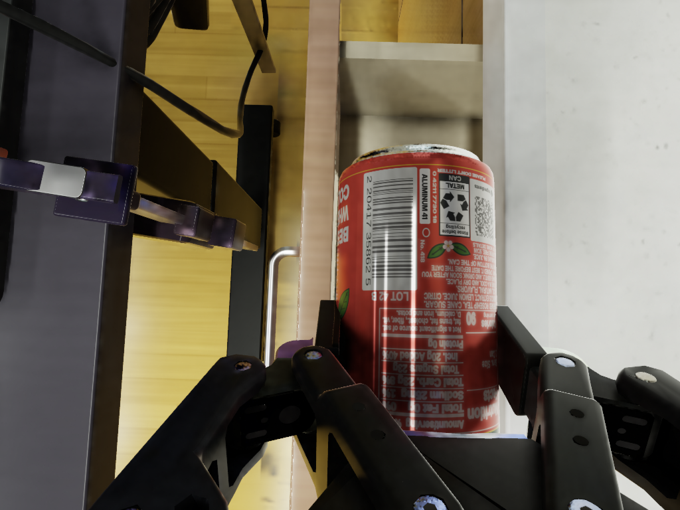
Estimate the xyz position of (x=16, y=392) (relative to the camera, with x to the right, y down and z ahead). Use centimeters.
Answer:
(-13.7, 5.8, 18.8)

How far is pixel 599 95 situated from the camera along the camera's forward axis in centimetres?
22.2

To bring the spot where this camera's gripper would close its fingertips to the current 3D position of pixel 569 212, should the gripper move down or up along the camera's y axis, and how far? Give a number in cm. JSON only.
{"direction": "up", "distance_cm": 4.7}

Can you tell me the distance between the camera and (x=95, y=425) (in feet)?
0.624

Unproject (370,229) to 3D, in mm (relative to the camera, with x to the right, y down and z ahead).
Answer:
(10, -8, 144)

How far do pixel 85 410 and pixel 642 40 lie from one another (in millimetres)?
314

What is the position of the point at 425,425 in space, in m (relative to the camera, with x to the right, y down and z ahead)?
(0.025, 0.050, 0.130)

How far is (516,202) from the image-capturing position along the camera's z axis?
0.217 meters

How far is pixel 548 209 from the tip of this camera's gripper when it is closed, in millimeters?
99

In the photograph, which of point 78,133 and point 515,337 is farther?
point 78,133

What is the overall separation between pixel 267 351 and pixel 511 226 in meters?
0.195

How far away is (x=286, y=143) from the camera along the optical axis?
109.8 centimetres

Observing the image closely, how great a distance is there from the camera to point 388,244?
14.0 centimetres

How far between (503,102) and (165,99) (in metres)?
0.174

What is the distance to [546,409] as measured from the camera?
98 mm

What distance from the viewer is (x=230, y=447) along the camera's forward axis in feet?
0.392

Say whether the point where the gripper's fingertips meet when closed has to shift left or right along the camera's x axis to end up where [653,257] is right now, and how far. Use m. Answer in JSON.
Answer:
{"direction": "right", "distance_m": 0.124}

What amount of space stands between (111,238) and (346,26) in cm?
109.5

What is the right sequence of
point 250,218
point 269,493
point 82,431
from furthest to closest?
1. point 269,493
2. point 250,218
3. point 82,431

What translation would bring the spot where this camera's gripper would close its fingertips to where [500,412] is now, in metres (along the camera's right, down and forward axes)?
(0.051, 0.050, 0.042)

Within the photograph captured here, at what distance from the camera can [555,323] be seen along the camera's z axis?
21.1cm

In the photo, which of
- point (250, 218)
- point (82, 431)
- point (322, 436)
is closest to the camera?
point (322, 436)

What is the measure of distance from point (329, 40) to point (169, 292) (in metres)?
0.918

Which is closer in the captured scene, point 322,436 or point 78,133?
point 322,436

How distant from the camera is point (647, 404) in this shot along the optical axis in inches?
4.36

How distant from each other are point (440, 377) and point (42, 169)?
14.8 centimetres
